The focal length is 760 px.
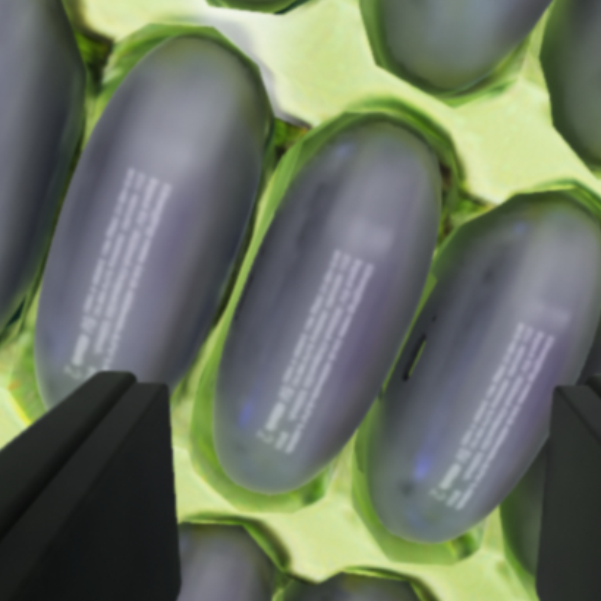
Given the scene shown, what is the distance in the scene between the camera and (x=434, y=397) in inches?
4.80

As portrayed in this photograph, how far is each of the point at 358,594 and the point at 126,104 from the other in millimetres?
94

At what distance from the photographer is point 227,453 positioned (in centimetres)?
12.6

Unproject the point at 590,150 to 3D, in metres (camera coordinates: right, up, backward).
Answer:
(0.046, 0.024, -0.119)

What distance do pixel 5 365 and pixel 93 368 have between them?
0.02 m

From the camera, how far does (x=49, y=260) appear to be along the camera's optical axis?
11.7 cm

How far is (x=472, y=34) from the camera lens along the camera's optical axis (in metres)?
0.11

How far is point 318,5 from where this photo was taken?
0.11m

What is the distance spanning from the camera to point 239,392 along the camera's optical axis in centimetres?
12.1

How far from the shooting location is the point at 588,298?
0.12m

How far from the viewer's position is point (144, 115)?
0.11 metres

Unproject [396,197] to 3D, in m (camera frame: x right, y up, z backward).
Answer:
(0.014, 0.015, -0.112)

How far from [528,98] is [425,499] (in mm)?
66

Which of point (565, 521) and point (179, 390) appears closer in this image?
point (565, 521)

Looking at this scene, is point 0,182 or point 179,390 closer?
point 0,182

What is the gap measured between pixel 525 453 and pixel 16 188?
0.291ft
